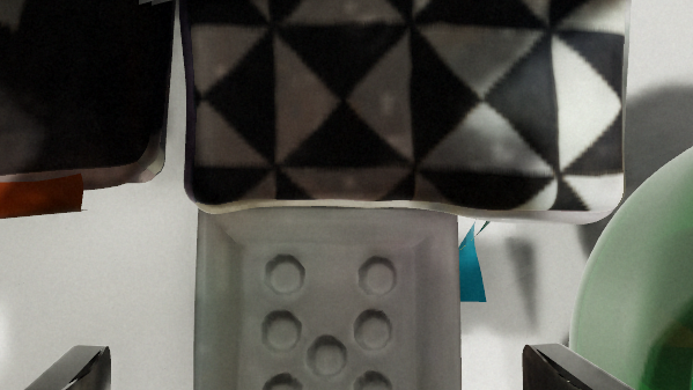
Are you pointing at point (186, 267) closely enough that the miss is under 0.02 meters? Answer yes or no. No
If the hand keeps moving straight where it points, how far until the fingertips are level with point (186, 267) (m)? Approximately 0.054 meters
